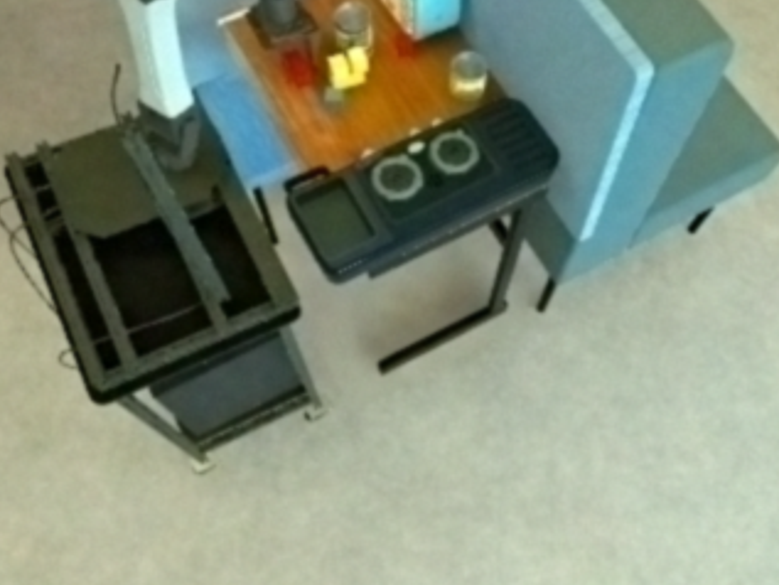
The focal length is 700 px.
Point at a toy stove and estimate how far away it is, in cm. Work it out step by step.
Position in the image: (475, 178)
Endpoints: (302, 238), (538, 122)
Size in pixels = √((538 - 302)² + (238 - 122)²) = 263 px
Real size ≈ 46.8 cm
Distance = focal length × real size / size in pixels = 700 × 46.8 / 263 = 124.6 cm
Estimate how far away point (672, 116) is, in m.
1.14
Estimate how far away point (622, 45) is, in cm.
98.5
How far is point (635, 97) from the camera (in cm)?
101.1
